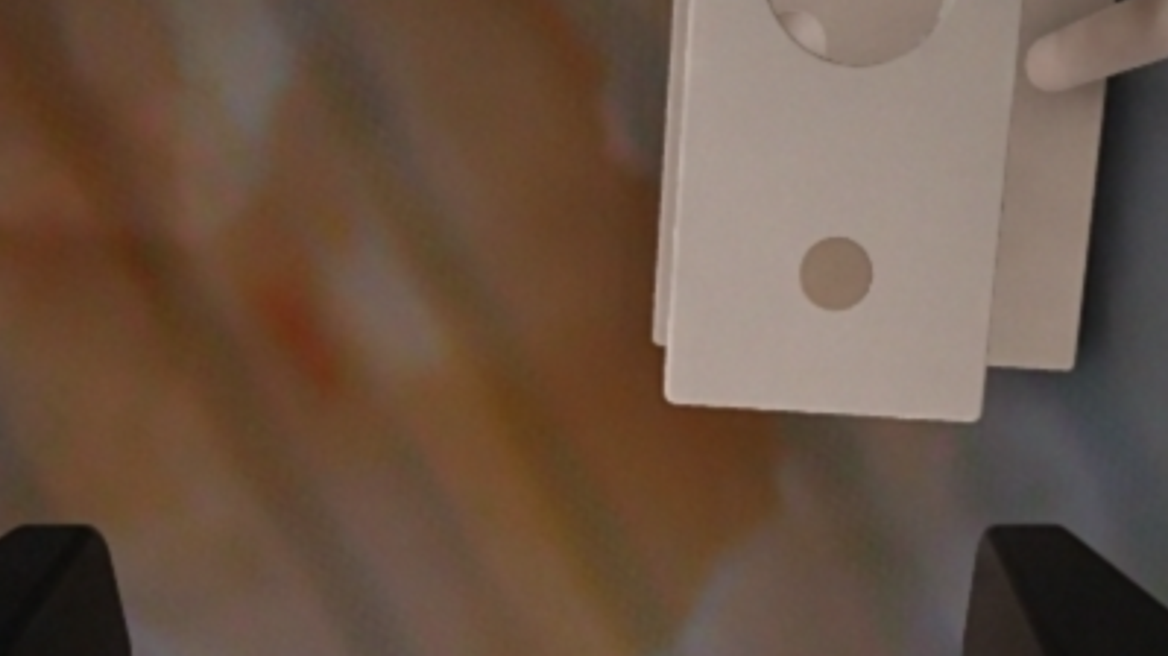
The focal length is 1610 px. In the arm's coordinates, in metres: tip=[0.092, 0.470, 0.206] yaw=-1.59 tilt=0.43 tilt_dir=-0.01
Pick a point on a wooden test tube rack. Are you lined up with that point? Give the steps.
Wooden test tube rack: at (941, 229)
Where the gripper would land: (608, 354)
Offset right in the picture ≈ 0.037 m
Offset up in the picture ≈ 0.019 m
Picture right, in the arm's axes = (cos(yaw), sin(yaw)) = (cos(-1.59), sin(-1.59)) = (-0.019, -1.000)
Picture up, in the arm's axes = (-sin(yaw), cos(yaw)) = (1.000, -0.019)
Move = offset right × picture right + offset up × picture up = 0.037 × (-0.019, -1.000) + 0.019 × (1.000, -0.019) = (0.018, -0.037) m
Target = tip + move = (0.092, 0.470) + (0.018, -0.037) = (0.110, 0.433) m
Distance to move = √(0.018² + (-0.037)²) = 0.041 m
Lined up (within 0.02 m)? 0.041 ≥ 0.02, so no
